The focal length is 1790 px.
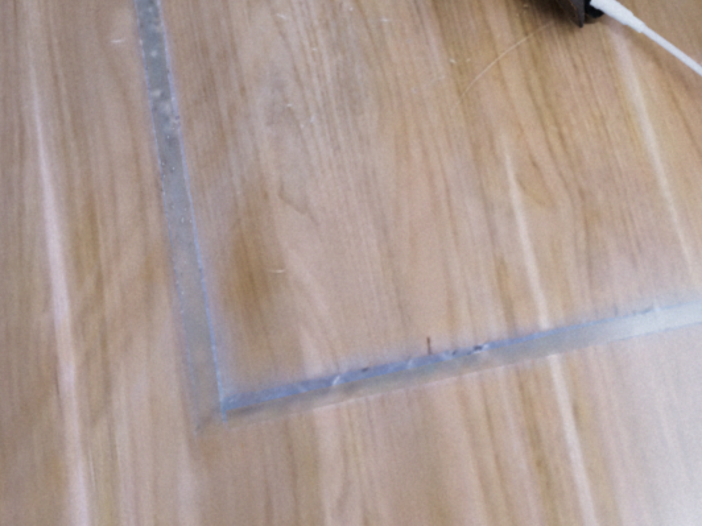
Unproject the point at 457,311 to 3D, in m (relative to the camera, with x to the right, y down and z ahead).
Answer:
(0.075, 0.035, 1.267)

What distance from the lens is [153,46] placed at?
4.633ft

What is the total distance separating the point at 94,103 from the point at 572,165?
376 mm

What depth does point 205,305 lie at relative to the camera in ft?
4.264

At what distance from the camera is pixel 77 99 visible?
140.0 centimetres

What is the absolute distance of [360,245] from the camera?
4.275 ft

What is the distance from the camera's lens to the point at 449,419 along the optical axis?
1.230 meters

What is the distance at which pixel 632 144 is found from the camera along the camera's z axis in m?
1.308

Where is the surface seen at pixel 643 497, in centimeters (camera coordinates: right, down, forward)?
(19.4, 15.6, 118.4)

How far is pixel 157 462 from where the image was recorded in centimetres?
124.8

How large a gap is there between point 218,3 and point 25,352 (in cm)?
32.4

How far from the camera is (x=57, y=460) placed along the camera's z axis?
126.0 cm

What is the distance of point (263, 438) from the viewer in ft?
4.084

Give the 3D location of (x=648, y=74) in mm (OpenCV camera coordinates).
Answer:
(223, -141, 1333)
